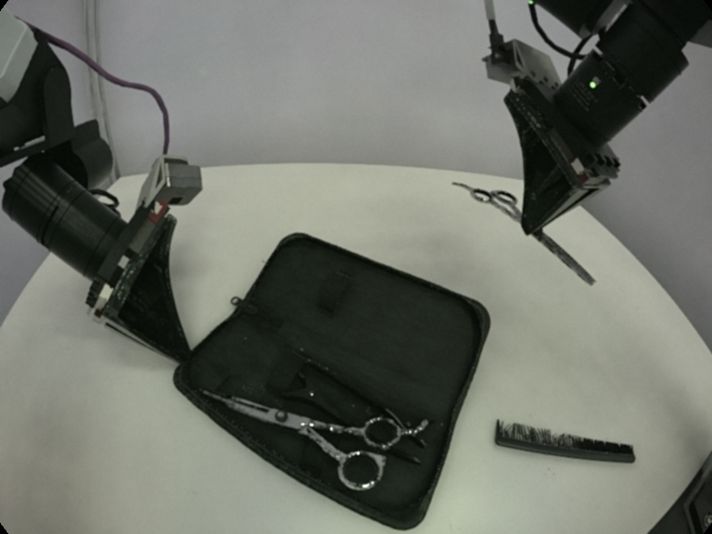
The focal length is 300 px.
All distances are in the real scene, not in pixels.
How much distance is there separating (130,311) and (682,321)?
2.585 ft

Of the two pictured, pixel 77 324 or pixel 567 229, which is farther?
pixel 567 229

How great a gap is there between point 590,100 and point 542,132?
4.8 cm

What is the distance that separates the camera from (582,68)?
134 mm

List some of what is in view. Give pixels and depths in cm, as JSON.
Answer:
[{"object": "silver thinning scissors", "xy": [472, 190], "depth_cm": 28.4}, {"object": "black comb", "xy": [609, 451], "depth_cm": 17.2}, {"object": "black hair clip", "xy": [321, 404], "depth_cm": 20.2}]

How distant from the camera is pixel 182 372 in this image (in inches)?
8.24

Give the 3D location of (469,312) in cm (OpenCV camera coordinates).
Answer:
(10.0, 4.0, 25.1)

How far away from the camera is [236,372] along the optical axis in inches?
8.88

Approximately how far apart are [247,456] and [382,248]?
0.281m

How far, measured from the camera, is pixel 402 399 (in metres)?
0.222

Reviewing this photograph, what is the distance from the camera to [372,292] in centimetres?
27.2

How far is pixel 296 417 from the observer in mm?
189

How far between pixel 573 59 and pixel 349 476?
0.370 metres

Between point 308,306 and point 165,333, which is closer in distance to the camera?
point 165,333

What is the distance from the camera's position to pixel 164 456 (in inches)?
6.33

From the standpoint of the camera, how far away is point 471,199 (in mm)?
531

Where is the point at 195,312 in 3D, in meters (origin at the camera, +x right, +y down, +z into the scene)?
(-0.161, 0.046, 0.271)

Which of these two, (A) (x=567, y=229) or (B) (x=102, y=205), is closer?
(B) (x=102, y=205)
